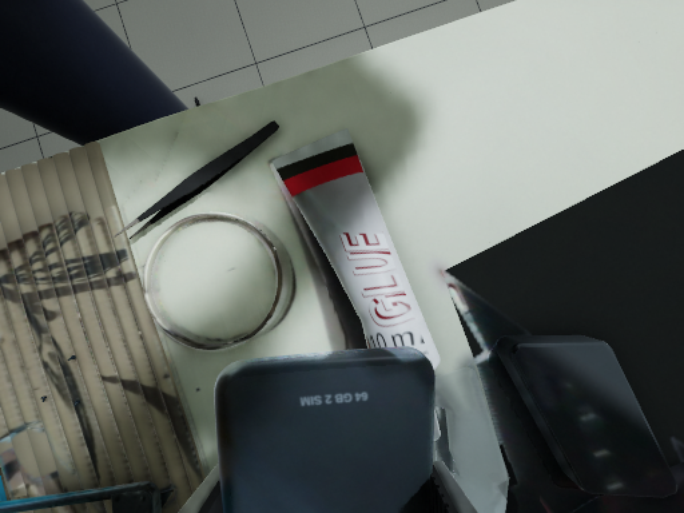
What depth does the camera see the thin ring near <171, 330> at, in mm?
=> about 165 millimeters
i need the depth for the black tweezers near <171, 203>
Report lengths in mm.
=> about 171 millimeters
what is distance of the spot at pixel <55, 413> to the camera
Report lengths in mm.
=> about 166 millimeters
Is the spot at pixel <46, 353> nearer the camera than the glue tube near <368, 270>, or is it the reverse?
=> the glue tube near <368, 270>
What's the range from the camera to the spot at pixel <223, 416>, in mm?
=> about 91 millimeters
please estimate depth for the spot at pixel <116, 66>
Report lengths in mm.
=> about 375 millimeters
Find the distance between the black power bank near <580, 409> and the camera. Report lengths in mm.
=> about 150 millimeters
